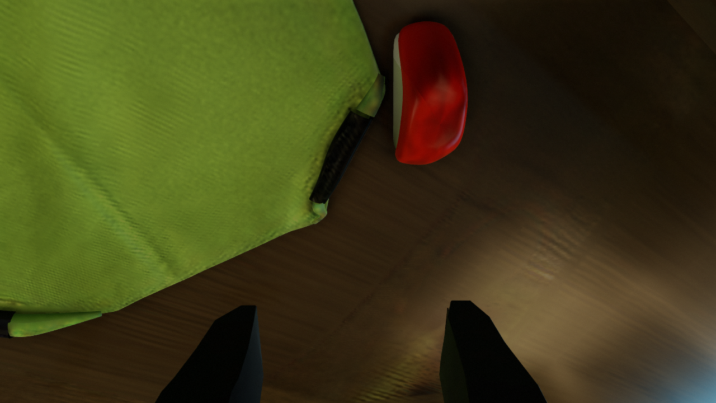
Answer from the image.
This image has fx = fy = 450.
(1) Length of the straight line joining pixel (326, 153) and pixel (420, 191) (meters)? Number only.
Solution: 0.059
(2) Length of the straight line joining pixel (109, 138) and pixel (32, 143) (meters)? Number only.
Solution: 0.031
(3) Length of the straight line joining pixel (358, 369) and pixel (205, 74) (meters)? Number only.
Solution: 0.222
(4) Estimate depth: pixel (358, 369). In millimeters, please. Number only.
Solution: 316
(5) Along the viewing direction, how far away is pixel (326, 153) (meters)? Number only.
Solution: 0.218
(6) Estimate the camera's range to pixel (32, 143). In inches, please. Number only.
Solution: 7.7
